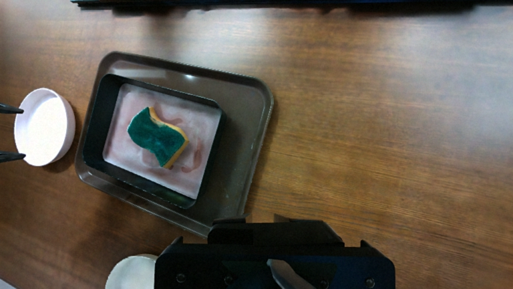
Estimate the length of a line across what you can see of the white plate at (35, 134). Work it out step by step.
Actual size ≈ 18.5 cm
Opposite edges: (45, 89), (45, 165)
Apparent size = 165 − 89 = 76 px
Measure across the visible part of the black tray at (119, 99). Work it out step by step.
Actual size ≈ 18.9 cm
Opposite edges: (138, 188), (166, 88)
Apparent size = √((166 − 138)² + (188 − 88)²) = 104 px
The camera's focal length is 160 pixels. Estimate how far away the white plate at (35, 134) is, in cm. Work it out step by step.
Distance = focal length × actual size / apparent size = 160 × 18.5 / 76 = 38.9 cm
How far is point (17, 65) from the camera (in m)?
0.44
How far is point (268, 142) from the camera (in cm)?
27.8
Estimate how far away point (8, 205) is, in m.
0.43
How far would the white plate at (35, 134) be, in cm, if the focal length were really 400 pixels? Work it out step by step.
Distance = focal length × actual size / apparent size = 400 × 18.5 / 76 = 97.4 cm
